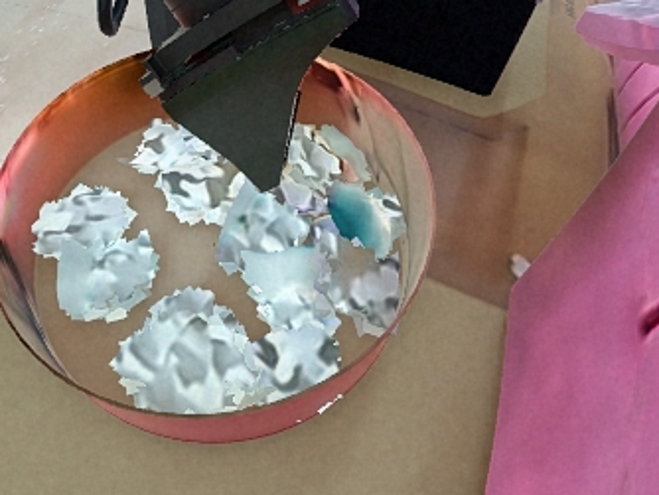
how far away is the spot at pixel 334,259 from the camera in this shot
29 cm

what is distance between the spot at pixel 334,259 and the spot at pixel 10,208
22 cm

depth from camera for the spot at pixel 10,208
26 cm

Depth to the spot at pixel 622,426, please.
14 cm

What is the depth value of the spot at pixel 369,227?
32 cm

Which of these two is further from the camera: the spot at pixel 81,89, the spot at pixel 583,300?
The spot at pixel 81,89

Calculate the distance from the spot at pixel 523,478 to the spot at pixel 81,89.
38 cm

